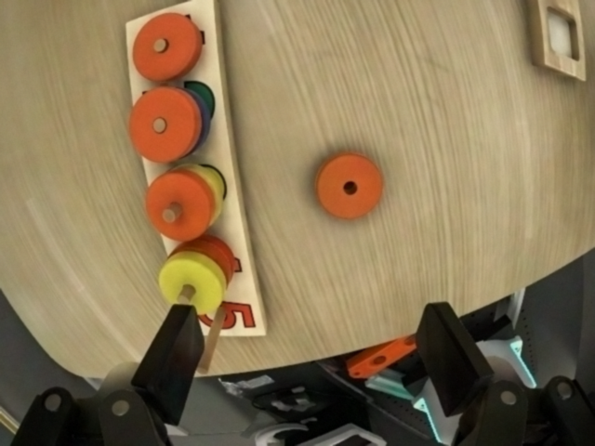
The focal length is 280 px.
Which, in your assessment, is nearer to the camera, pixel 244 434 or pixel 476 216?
pixel 476 216

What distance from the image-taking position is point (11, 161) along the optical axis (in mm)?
149

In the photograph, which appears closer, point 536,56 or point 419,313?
point 536,56

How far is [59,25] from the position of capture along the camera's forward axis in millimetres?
111

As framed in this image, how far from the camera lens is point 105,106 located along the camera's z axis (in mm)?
138

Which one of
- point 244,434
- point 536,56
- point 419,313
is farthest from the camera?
point 244,434

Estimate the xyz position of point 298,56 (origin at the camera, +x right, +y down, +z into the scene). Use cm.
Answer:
(0.1, -8.8, 13.1)

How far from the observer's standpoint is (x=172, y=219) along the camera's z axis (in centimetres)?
12.1

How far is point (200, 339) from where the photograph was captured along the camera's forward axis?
0.089m

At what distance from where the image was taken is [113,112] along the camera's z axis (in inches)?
5.53

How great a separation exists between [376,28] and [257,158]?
0.100 m

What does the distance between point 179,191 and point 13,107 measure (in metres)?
0.194

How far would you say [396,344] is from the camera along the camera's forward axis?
30.6 cm

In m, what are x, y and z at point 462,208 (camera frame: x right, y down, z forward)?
(0.109, -0.009, 0.163)

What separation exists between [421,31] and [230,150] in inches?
5.02

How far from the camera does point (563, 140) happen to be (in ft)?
0.457

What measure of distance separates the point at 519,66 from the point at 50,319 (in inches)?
19.05
